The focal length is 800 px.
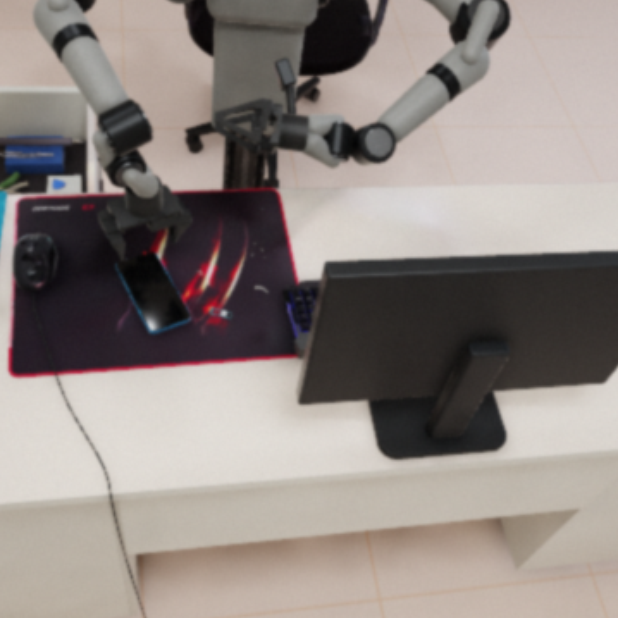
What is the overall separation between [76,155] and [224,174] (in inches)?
14.02

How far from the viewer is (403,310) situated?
39.97 inches

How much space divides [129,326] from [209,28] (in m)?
1.272

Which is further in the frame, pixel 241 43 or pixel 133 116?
pixel 241 43

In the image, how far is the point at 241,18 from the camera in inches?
56.79

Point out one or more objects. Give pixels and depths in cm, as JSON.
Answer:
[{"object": "black phone", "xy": [140, 281], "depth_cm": 139.8}, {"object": "desktop monitor", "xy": [481, 317], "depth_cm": 105.6}]

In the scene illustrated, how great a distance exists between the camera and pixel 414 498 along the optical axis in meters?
1.437

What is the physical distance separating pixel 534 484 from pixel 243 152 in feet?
3.267

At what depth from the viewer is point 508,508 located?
5.114 feet

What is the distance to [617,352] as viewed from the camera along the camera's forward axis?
119.1cm

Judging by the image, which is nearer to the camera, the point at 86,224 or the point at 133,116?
the point at 133,116

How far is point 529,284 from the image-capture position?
3.317 ft

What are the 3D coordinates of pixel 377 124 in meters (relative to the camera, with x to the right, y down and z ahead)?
(0.110, -0.294, 1.285)

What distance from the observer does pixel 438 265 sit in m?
0.969

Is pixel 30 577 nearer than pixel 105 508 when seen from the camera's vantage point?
No

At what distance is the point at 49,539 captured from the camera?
1.358 m

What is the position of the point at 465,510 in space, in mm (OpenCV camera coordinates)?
(303, 389, 1530)

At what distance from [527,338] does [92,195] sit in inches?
33.93
